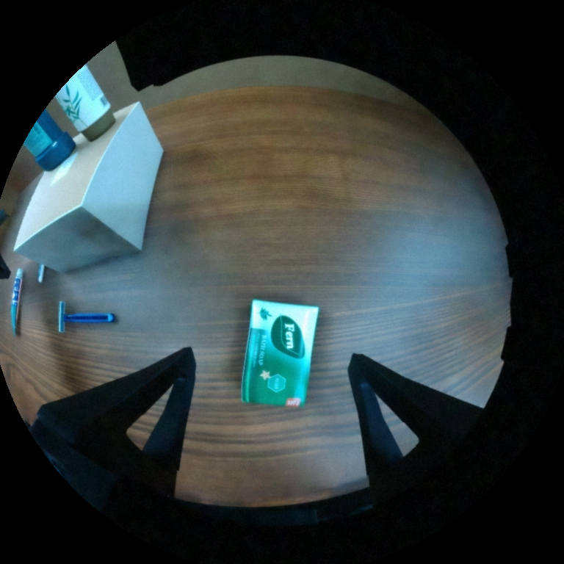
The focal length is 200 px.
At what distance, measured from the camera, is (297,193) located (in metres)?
0.224

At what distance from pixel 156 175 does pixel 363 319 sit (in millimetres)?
327

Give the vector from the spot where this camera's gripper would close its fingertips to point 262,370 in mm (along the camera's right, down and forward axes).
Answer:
(-11, 28, 52)

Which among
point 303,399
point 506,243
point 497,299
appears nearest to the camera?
point 303,399

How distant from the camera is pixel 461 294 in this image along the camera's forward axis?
0.674 ft

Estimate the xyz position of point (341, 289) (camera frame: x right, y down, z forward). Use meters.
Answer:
(0.060, 0.008, 0.198)

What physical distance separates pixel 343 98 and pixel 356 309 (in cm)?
46.1

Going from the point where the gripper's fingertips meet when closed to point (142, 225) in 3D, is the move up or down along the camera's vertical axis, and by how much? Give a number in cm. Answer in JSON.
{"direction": "up", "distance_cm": 10.9}

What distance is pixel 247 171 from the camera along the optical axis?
0.230m

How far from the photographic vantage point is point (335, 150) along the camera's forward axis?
0.822 feet

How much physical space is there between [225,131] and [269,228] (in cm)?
20.7

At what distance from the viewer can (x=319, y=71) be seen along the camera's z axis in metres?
0.274

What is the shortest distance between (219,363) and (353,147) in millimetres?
346

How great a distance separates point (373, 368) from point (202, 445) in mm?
194

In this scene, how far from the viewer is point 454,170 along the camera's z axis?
27.8 centimetres

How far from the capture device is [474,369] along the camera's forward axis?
7.05 inches

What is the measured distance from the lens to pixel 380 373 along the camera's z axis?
0.068 m

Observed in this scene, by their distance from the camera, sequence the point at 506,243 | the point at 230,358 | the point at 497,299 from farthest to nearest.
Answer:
the point at 506,243
the point at 497,299
the point at 230,358

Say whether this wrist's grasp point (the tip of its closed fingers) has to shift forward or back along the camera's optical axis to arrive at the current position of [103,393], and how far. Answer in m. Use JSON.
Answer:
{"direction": "back", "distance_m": 0.060}

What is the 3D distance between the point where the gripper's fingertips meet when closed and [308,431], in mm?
127

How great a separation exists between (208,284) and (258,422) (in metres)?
0.145

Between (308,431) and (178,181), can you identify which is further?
(178,181)

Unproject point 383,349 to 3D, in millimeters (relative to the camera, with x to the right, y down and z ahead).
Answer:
(106, 71, 184)

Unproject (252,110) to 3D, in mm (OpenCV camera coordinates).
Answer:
(-54, -313, 273)

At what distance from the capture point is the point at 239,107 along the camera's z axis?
27.6 cm

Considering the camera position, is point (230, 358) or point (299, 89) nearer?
point (230, 358)

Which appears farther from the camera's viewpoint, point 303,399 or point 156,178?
point 156,178
